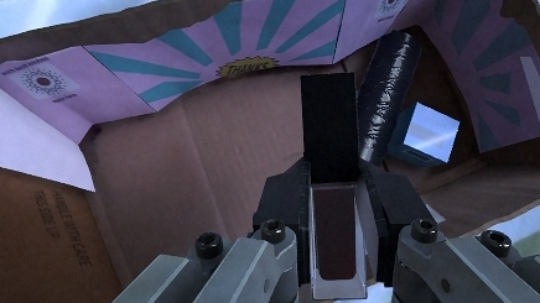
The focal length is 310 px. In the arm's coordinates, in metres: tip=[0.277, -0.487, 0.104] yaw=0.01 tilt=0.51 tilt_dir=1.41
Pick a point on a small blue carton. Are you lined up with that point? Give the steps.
Small blue carton: at (429, 128)
Going straight down, the gripper lands at: (308, 176)
Gap right in the picture ≈ 0.088 m
Gap up in the picture ≈ 0.034 m
Picture right, in the arm's axes = (cos(yaw), sin(yaw)) = (cos(0.01), sin(0.01)) = (1.000, 0.010)
Picture up, in the arm's axes = (-sin(yaw), cos(yaw)) = (-0.010, 1.000)
Move = gap right · picture right + gap up · picture up = 0.088 · (1.000, 0.010) + 0.034 · (-0.010, 1.000) = (0.088, 0.035) m
Target = tip + move = (0.277, -0.487) + (0.088, 0.035) = (0.365, -0.452) m
Distance to move = √(0.088² + 0.035²) = 0.095 m
Lined up (within 0.02 m)? 0.095 ≥ 0.02, so no
